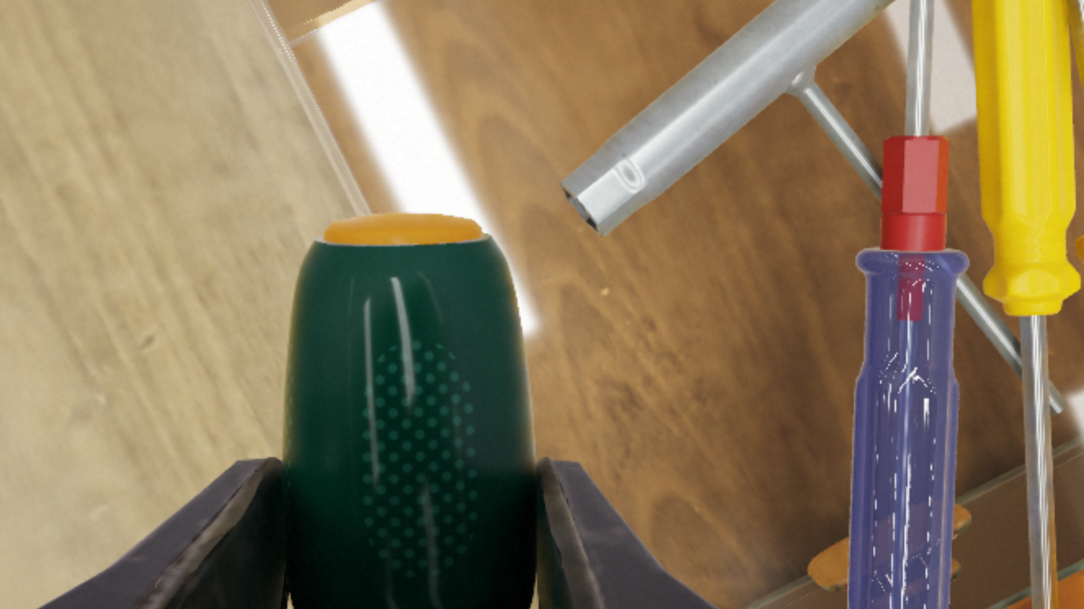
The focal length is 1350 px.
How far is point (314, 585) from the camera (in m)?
0.133
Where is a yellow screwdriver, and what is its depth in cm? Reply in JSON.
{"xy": [1021, 185], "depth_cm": 26.6}
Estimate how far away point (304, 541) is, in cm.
13.3
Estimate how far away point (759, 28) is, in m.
0.264
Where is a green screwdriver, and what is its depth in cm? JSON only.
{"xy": [431, 301], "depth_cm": 12.8}
